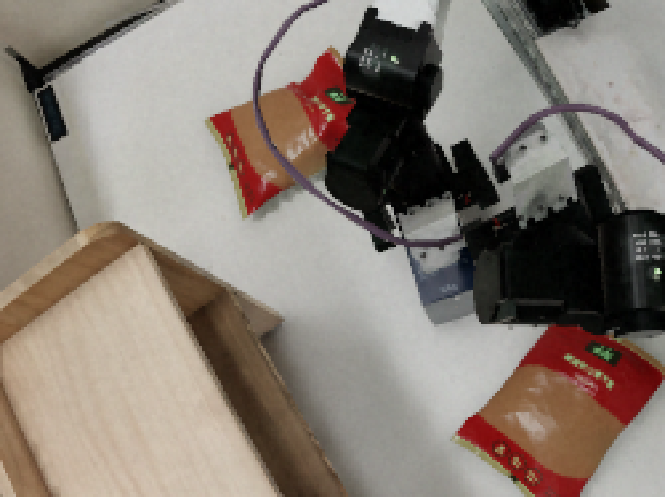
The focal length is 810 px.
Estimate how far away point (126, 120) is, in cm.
122.2
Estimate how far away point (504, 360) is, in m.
1.034
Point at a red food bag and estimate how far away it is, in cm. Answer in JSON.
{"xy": [565, 415], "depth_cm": 94.8}
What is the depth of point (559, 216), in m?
0.678
